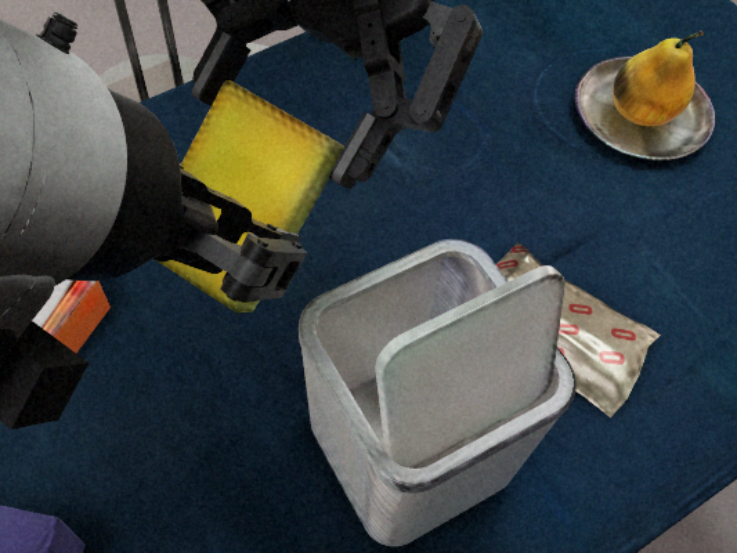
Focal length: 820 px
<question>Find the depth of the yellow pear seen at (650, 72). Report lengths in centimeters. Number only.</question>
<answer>76.9</answer>
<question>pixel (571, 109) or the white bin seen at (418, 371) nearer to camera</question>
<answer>white bin seen at (418, 371)</answer>
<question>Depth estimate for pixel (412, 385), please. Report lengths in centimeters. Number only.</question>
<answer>43.2</answer>
